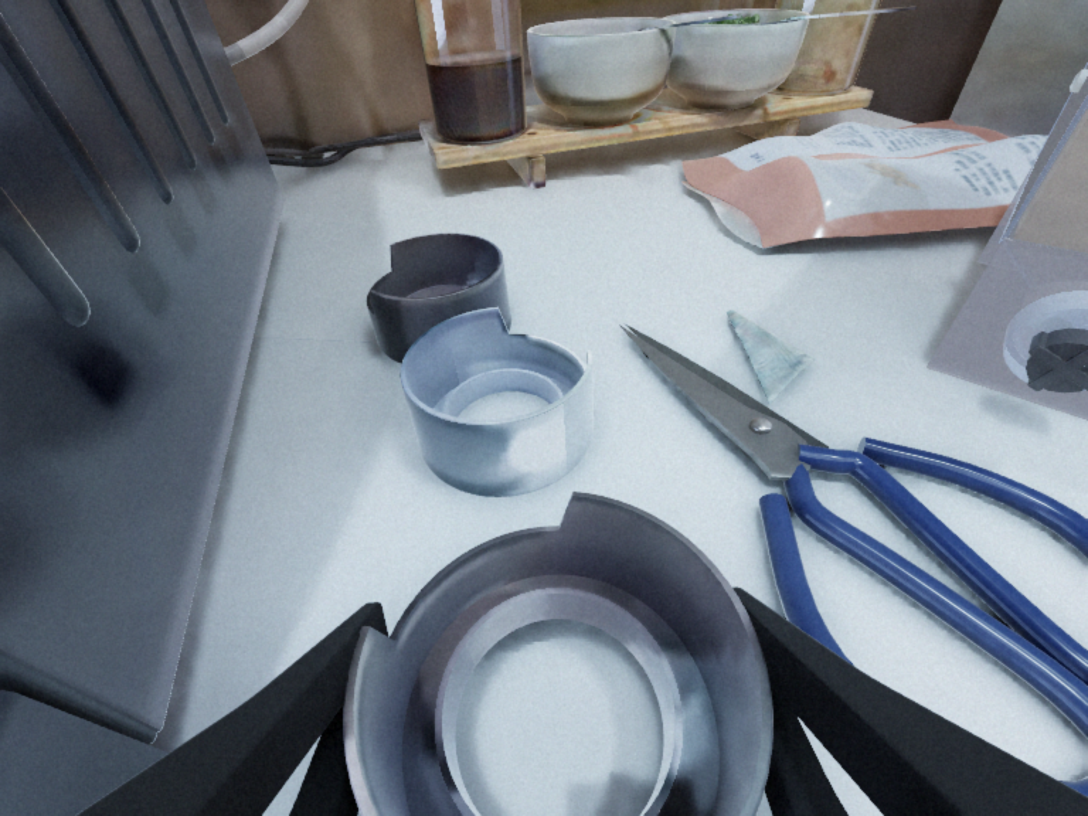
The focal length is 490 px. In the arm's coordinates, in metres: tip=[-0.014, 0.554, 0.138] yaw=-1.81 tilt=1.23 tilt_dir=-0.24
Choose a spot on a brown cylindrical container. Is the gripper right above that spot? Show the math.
Brown cylindrical container: at (485, 67)
Spot straight below the gripper: (559, 685)
Error right in the image ≈ -0.031 m
Error up in the image ≈ 0.371 m
Image right, in the arm's axes = (cos(yaw), sin(yaw)) = (cos(-1.81), sin(-1.81)) = (-0.237, -0.972)
Image up, in the arm's axes = (-sin(yaw), cos(yaw)) = (0.972, -0.237)
Move = error right × image right + error up × image up = -0.031 × (-0.237, -0.972) + 0.371 × (0.972, -0.237) = (0.368, -0.058) m
New position = tip + move = (-0.014, 0.554) + (0.368, -0.058) = (0.354, 0.496) m
Distance to move = √(0.368² + (-0.058)²) = 0.373 m
Lined up (within 0.02 m)? 0.373 ≥ 0.02, so no
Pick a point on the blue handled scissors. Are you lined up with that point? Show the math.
Blue handled scissors: at (1050, 645)
Spot straight below the gripper: (559, 685)
Error right in the image ≈ 0.127 m
Error up in the image ≈ 0.001 m
Image right, in the arm's axes = (cos(yaw), sin(yaw)) = (cos(-1.81), sin(-1.81)) = (-0.237, -0.972)
Image up, in the arm's axes = (-sin(yaw), cos(yaw)) = (0.972, -0.237)
Move = error right × image right + error up × image up = 0.127 × (-0.237, -0.972) + 0.001 × (0.972, -0.237) = (-0.029, -0.124) m
New position = tip + move = (-0.014, 0.554) + (-0.029, -0.124) = (-0.043, 0.430) m
Distance to move = √((-0.029)² + (-0.124)²) = 0.127 m
Lined up (within 0.02 m)? 0.127 ≥ 0.02, so no
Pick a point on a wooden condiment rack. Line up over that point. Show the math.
Wooden condiment rack: at (690, 119)
Spot straight below the gripper: (559, 685)
Error right in the image ≈ 0.134 m
Error up in the image ≈ 0.424 m
Image right, in the arm's axes = (cos(yaw), sin(yaw)) = (cos(-1.81), sin(-1.81)) = (-0.237, -0.972)
Image up, in the arm's axes = (-sin(yaw), cos(yaw)) = (0.972, -0.237)
Move = error right × image right + error up × image up = 0.134 × (-0.237, -0.972) + 0.424 × (0.972, -0.237) = (0.380, -0.231) m
New position = tip + move = (-0.014, 0.554) + (0.380, -0.231) = (0.366, 0.323) m
Distance to move = √(0.380² + (-0.231)²) = 0.445 m
Lined up before the move (within 0.02 m)? 0.445 ≥ 0.02, so no
